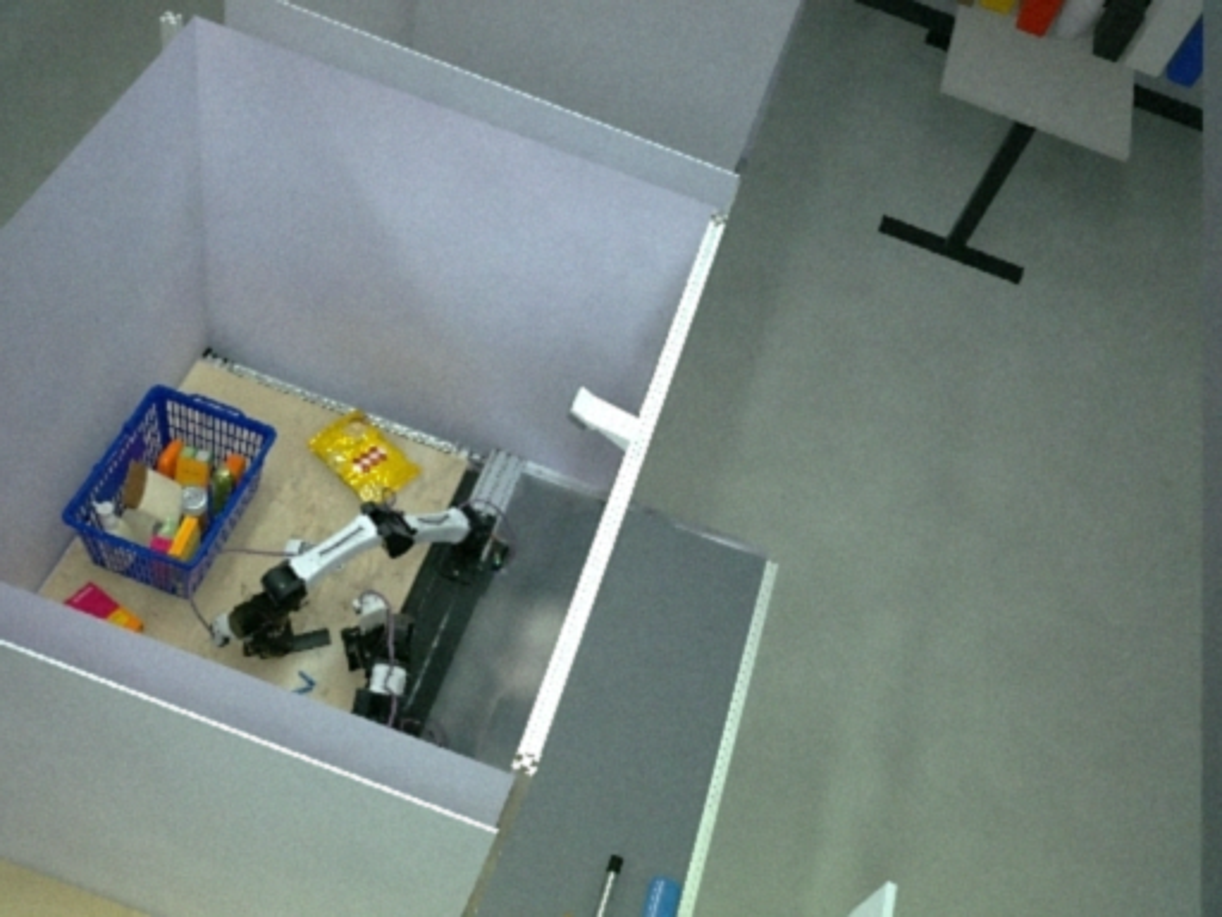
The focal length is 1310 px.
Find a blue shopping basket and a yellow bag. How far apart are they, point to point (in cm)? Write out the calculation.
Blue shopping basket: pixel (163, 392), depth ≈ 286.3 cm
Yellow bag: pixel (378, 469), depth ≈ 306.6 cm
Difference in the image plane ≈ 46.5 cm
Depth difference = 306.6 - 286.3 = 20.3 cm
Total distance = sqrt(difference in the image plane^2 + depth difference^2) = sqrt(46.5^2 + 20.3^2) = 50.7 cm
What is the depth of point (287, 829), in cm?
187.7
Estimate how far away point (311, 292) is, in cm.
298.5
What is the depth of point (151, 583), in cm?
278.4
